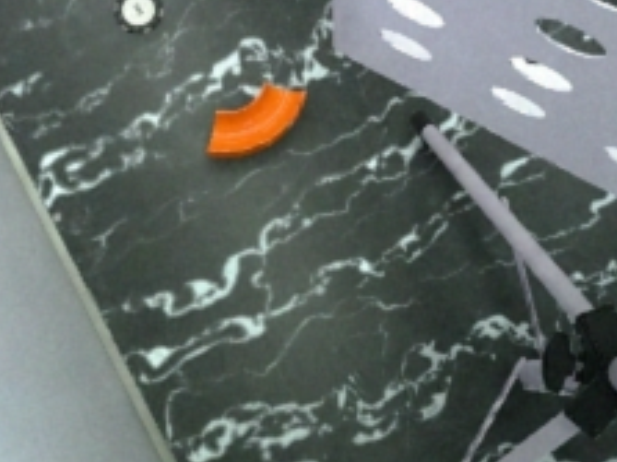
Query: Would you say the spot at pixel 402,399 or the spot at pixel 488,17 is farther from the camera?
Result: the spot at pixel 402,399
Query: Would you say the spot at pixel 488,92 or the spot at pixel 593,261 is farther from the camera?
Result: the spot at pixel 593,261
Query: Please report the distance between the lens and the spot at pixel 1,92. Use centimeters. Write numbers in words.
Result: eighty-nine centimetres
